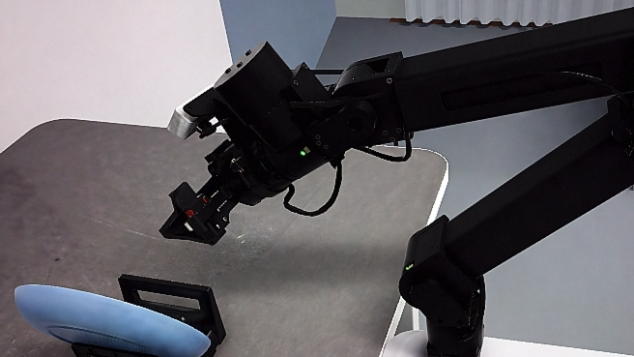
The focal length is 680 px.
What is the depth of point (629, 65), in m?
0.498
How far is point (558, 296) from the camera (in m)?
1.915
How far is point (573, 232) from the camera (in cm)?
212.5
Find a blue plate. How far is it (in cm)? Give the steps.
Location: (70, 322)
Endpoints: (15, 304), (209, 346)
Size in pixels = sqrt((209 - 15)**2 + (346 - 304)**2) = 198 px
True size ~ 18.4 cm
Distance = focal length * true size / size in pixels = 680 * 18.4 / 198 = 63.2 cm
